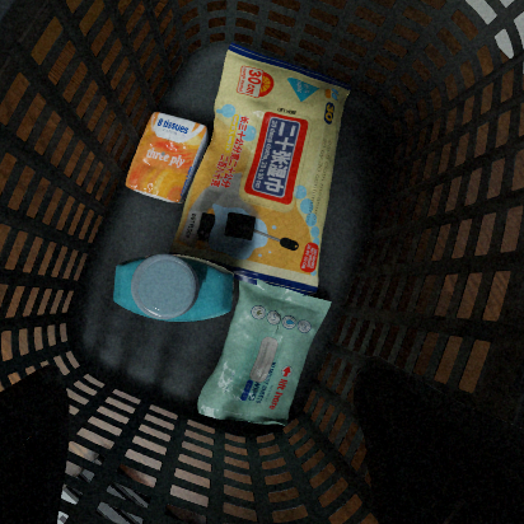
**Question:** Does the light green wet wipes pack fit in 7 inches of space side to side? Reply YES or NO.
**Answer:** YES.

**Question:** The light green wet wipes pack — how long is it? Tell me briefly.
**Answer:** It comes to about 4.9 inches.

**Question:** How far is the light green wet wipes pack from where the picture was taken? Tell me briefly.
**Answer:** Depth: 13.1 inches.

